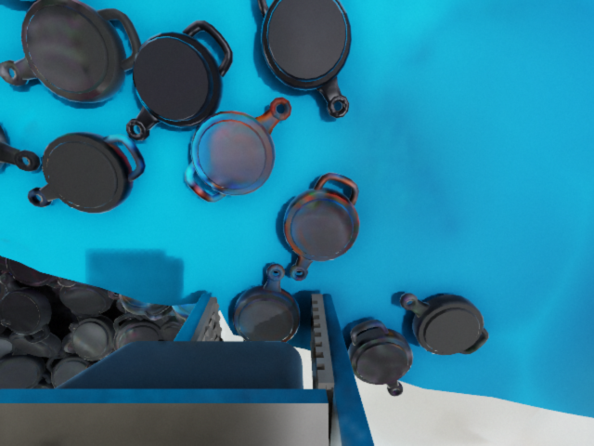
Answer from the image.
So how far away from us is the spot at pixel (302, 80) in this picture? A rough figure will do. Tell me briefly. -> The camera is 8 centimetres from the spot at pixel (302, 80).
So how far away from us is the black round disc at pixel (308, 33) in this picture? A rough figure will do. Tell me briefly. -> The camera is 8 centimetres from the black round disc at pixel (308, 33).
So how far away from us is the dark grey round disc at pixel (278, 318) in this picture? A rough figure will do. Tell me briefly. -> The camera is 11 centimetres from the dark grey round disc at pixel (278, 318).
